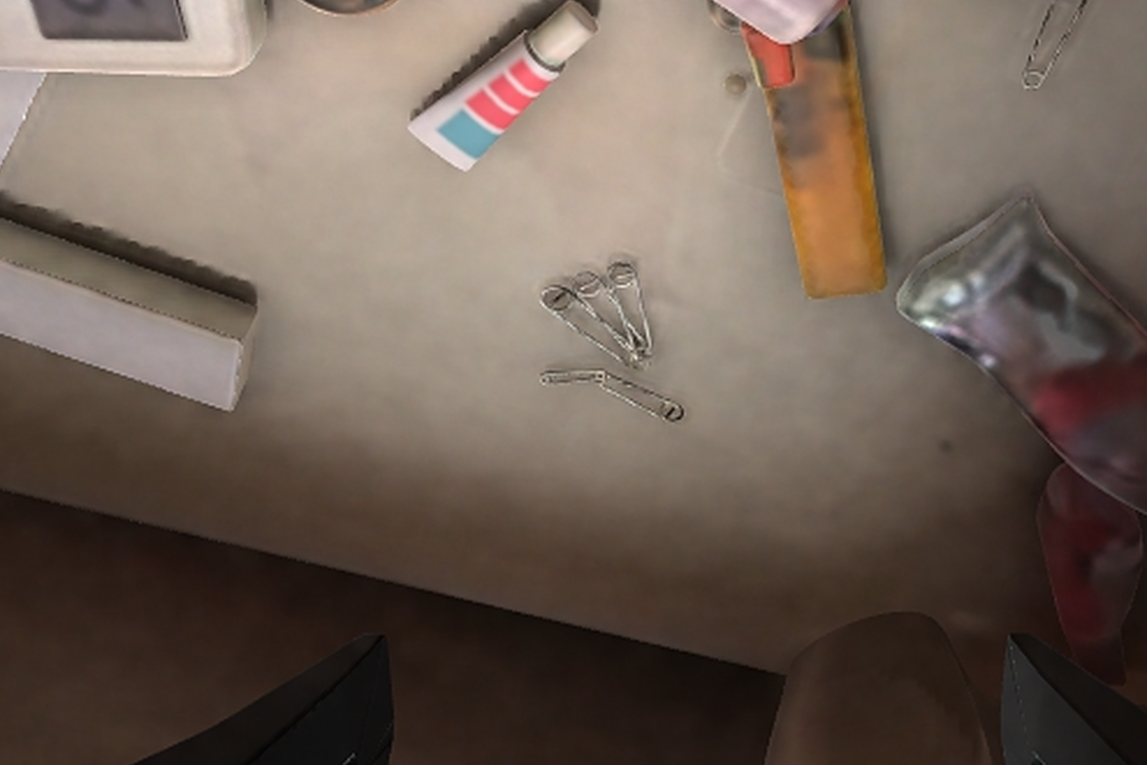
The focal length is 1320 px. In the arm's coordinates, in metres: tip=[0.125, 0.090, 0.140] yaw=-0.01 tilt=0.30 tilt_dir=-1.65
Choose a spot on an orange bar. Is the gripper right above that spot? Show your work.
Orange bar: pixel (839, 256)
Where the gripper would land: (723, 45)
Offset right in the image ~ 0.027 m
Offset up in the image ~ -0.050 m
Image right, in the arm's axes = (cos(yaw), sin(yaw)) = (cos(-0.01), sin(-0.01)) = (1.000, -0.010)
Image up, in the arm's axes = (-sin(yaw), cos(yaw)) = (0.010, 1.000)
Move = offset right * image right + offset up * image up = 0.027 * (1.000, -0.010) + (-0.050) * (0.010, 1.000) = (0.026, -0.050) m
Goal = tip + move = (0.125, 0.090) + (0.026, -0.050) = (0.151, 0.040) m
Length of the move = sqrt(0.026**2 + (-0.050)**2) = 0.056 m
Lined up (within 0.02 m)? 0.056 >= 0.02, so no
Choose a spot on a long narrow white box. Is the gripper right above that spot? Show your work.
Long narrow white box: pixel (86, 321)
Where the gripper would land: (723, 45)
Offset right in the image ~ -0.151 m
Offset up in the image ~ -0.068 m
Image right, in the arm's axes = (cos(yaw), sin(yaw)) = (cos(-0.01), sin(-0.01)) = (1.000, -0.010)
Image up, in the arm's axes = (-sin(yaw), cos(yaw)) = (0.010, 1.000)
Move = offset right * image right + offset up * image up = -0.151 * (1.000, -0.010) + (-0.068) * (0.010, 1.000) = (-0.152, -0.066) m
Goal = tip + move = (0.125, 0.090) + (-0.152, -0.066) = (-0.027, 0.024) m
Length of the move = sqrt((-0.152)**2 + (-0.066)**2) = 0.166 m
Lined up (within 0.02 m)? 0.166 >= 0.02, so no
